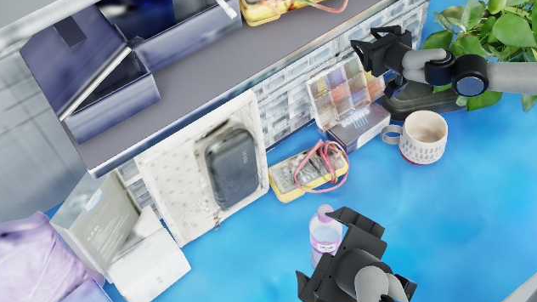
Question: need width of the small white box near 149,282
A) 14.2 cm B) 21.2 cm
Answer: A) 14.2 cm

